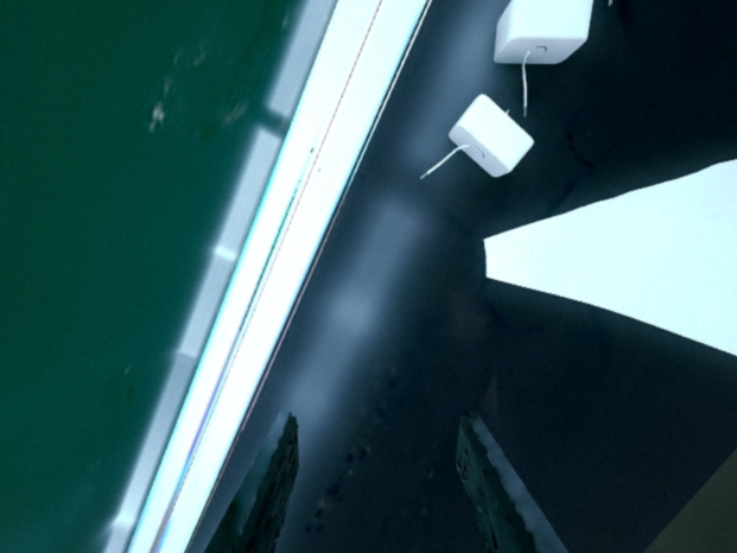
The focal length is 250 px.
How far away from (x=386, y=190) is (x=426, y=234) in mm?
37

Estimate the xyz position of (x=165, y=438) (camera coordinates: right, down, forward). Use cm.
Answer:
(-15.2, 12.0, 18.6)

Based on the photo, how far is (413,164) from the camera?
0.492 ft

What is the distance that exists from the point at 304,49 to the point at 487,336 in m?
0.207

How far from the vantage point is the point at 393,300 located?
166 mm

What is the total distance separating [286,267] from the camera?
0.521 ft

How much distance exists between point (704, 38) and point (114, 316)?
1.283 ft

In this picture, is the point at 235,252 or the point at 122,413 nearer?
the point at 235,252

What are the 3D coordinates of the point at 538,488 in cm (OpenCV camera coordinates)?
(13.3, 16.6, 19.6)

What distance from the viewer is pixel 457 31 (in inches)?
5.40

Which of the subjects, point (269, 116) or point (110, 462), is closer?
point (269, 116)

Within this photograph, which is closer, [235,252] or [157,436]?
[235,252]

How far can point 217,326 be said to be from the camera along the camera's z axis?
0.166m

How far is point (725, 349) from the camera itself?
0.171m

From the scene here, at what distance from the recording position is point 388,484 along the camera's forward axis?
0.194 m

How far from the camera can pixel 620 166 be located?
0.495ft

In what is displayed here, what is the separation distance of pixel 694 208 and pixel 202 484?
38.6cm
